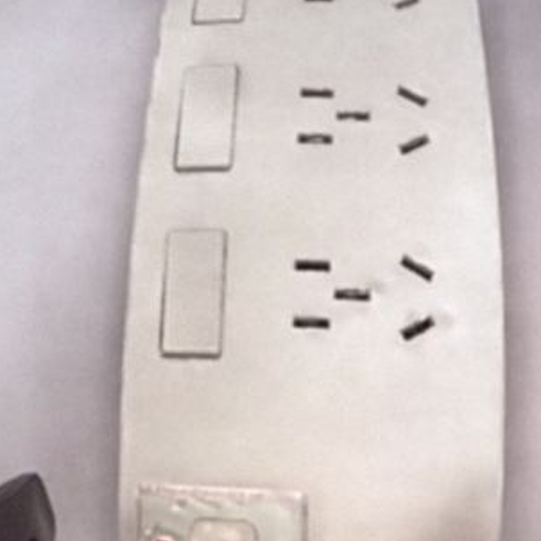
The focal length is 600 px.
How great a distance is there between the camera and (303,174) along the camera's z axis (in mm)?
138

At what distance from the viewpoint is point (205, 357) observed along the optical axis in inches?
5.14

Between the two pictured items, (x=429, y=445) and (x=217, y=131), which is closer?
(x=429, y=445)

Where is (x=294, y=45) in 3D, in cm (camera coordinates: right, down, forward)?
(0.6, -5.8, 14.7)

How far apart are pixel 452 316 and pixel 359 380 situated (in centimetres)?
2.5

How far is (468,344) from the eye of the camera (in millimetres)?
125

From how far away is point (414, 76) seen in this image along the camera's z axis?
14.2cm

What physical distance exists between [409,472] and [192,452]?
0.047m

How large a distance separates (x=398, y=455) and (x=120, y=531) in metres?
0.065

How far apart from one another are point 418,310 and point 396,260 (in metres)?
0.012

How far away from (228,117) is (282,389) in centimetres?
6.6

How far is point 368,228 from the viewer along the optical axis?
0.437ft

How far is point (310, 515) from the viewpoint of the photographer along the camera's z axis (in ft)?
0.390

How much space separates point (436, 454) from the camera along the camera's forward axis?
0.392ft

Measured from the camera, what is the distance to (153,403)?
128 millimetres

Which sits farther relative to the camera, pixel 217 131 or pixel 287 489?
pixel 217 131

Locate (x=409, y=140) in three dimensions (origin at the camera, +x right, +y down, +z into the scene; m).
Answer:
(0.033, -0.032, 0.138)

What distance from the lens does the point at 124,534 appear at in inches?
4.77

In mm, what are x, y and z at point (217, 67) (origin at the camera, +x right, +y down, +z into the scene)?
(-14, -51, 144)

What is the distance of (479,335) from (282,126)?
0.220ft
